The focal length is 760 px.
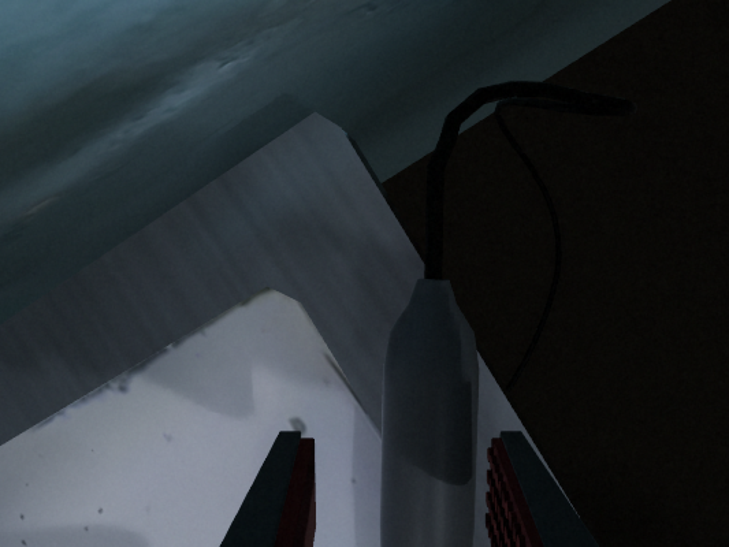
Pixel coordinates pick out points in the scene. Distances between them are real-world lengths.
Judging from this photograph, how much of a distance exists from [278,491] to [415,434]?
50 mm

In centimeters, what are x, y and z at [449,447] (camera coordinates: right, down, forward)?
(2.0, 4.1, 17.9)

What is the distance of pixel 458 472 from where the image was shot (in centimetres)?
18.1

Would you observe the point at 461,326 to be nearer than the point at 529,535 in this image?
No

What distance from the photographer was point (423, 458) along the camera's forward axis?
0.179m

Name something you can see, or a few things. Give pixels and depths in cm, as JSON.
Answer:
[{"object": "black cord", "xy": [546, 89], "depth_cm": 21.5}]

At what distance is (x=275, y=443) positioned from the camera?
0.158m

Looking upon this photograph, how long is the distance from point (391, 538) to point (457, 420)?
0.034 metres

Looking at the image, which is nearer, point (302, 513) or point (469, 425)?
point (302, 513)

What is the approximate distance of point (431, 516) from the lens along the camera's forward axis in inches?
7.06

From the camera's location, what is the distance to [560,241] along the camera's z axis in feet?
1.862

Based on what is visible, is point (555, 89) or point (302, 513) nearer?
point (302, 513)

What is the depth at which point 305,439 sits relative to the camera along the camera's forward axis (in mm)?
162

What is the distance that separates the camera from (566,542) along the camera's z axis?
120mm

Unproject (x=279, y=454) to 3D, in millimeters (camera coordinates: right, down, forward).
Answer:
(-17, 36, 152)

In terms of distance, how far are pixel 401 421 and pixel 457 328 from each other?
26 mm

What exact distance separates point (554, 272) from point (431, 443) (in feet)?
1.356

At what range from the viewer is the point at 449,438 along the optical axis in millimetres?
179
